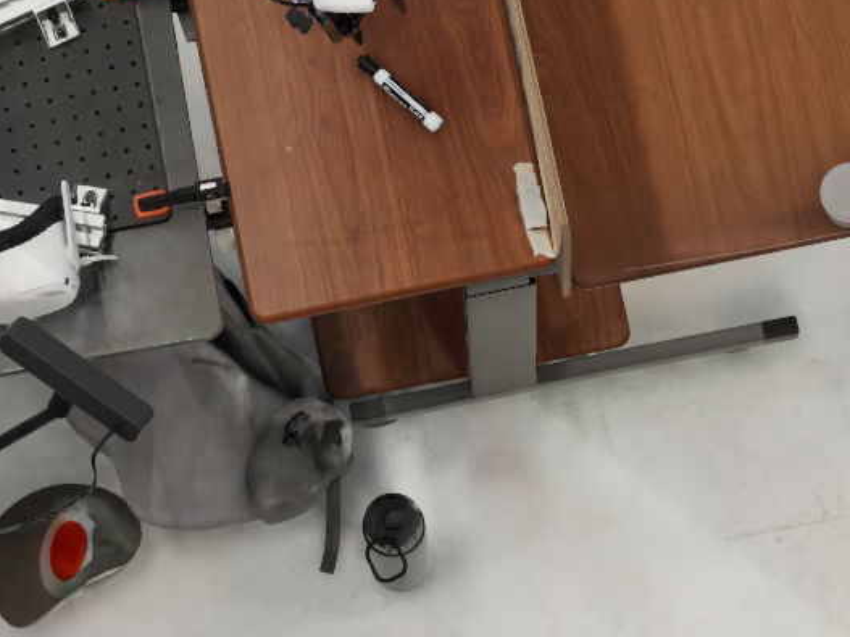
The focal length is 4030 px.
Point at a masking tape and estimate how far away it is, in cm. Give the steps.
Pixel: (531, 194)
Edge pixels: (520, 163), (536, 227)
Span in pixels = sqrt((536 - 520)^2 + (227 - 163)^2) = 66 px
Physical span: about 7.7 cm
Distance = focal length * physical span / span in pixels = 4030 * 7.7 / 66 = 470.2 cm
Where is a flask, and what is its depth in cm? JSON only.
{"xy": [397, 549], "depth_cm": 493.8}
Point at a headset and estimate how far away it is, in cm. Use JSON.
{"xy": [18, 262], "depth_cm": 441.1}
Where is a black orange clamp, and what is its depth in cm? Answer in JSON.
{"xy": [212, 212], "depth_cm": 462.1}
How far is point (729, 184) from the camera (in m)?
4.643
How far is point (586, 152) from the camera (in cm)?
466.7
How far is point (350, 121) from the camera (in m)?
4.571
